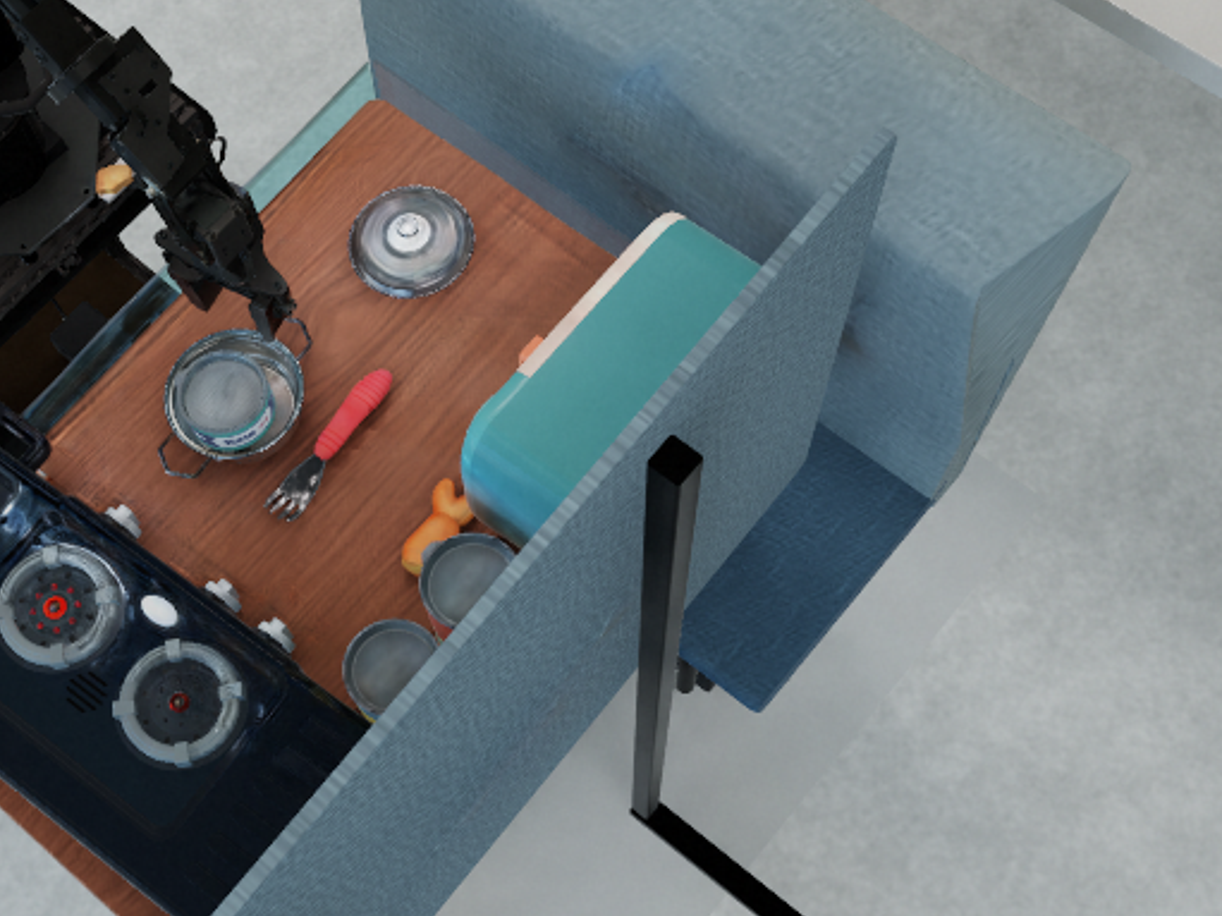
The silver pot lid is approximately 9.4 centimeters in width.
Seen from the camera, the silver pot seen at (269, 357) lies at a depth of 114.2 centimeters.
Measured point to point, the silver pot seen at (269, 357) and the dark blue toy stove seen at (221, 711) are 27.9 centimeters apart.
